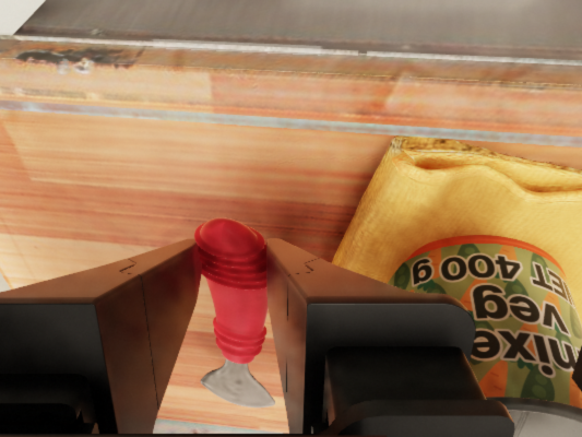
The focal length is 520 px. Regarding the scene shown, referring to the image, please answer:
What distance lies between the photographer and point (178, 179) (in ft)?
0.58

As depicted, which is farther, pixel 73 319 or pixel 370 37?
pixel 370 37

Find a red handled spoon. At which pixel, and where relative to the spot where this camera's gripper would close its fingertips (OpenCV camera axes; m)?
[240,251], offset (0.002, 0.000, -0.016)

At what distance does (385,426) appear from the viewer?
0.241 ft

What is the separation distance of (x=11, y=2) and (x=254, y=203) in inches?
7.39

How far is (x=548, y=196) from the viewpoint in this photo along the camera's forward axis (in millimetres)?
152

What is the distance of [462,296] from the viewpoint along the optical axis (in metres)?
0.15

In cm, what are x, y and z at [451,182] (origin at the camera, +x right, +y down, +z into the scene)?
(4.5, -1.0, 14.7)

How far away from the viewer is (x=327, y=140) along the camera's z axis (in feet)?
0.53

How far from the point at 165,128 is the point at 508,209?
107 mm

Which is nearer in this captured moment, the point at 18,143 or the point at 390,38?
the point at 18,143

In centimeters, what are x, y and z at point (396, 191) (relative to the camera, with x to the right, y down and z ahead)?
(3.0, -0.8, 14.8)

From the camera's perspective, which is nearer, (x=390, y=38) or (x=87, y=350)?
(x=87, y=350)

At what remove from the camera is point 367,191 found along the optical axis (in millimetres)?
163

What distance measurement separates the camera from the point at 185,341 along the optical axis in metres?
0.26

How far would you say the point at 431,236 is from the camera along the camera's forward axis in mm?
169

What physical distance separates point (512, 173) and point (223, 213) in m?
0.10

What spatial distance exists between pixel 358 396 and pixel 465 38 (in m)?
0.17
